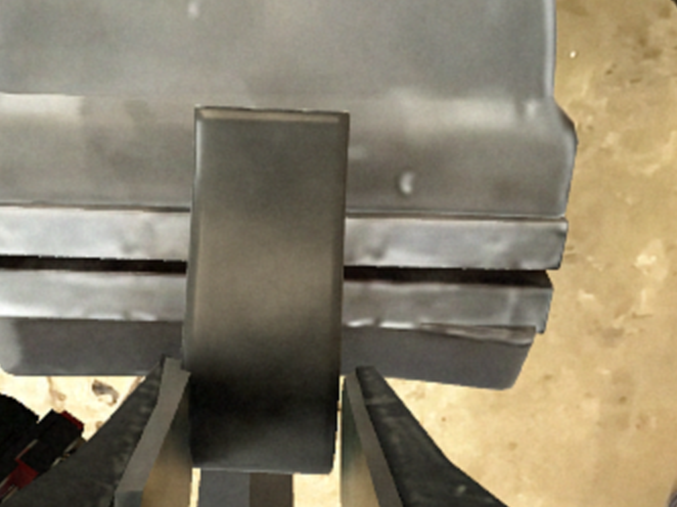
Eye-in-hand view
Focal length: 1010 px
* **distance point (322, 321) to point (293, 9) (millimeters):** 73
* **sensor-to-point (481, 352) distance (millimeters):** 214
* **closer to camera (point (322, 321) vs point (549, 199)):** point (322, 321)
